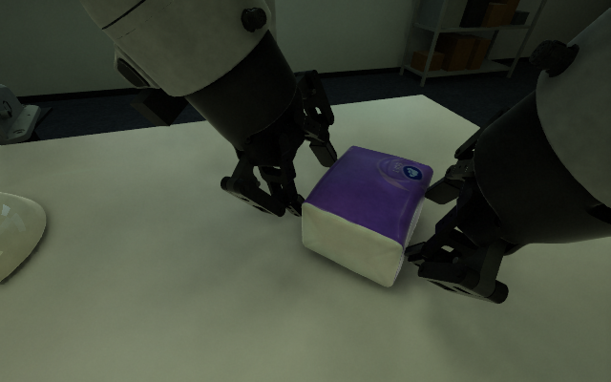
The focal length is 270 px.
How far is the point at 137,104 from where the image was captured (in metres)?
0.21

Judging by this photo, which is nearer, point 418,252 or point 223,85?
point 223,85

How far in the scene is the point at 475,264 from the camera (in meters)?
0.16

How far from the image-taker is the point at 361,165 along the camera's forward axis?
0.934ft

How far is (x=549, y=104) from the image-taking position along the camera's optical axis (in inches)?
3.99

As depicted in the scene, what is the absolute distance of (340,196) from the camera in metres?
0.25

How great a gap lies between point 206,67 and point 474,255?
18.9 cm

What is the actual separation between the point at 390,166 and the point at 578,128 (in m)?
0.19

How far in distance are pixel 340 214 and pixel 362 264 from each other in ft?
0.17

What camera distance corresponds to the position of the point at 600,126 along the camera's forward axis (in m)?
0.09

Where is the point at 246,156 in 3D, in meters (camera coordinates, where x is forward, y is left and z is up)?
(0.213, 0.046, 0.027)

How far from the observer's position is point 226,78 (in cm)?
16.4

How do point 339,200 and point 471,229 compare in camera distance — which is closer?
point 471,229

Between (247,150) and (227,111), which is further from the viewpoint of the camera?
(247,150)

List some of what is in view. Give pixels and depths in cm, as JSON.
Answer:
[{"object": "purple tissue pack", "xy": [348, 223], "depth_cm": 22.9}]

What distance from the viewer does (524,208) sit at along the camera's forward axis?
0.416 ft

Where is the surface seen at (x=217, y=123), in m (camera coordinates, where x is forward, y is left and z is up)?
(0.194, 0.062, 0.048)
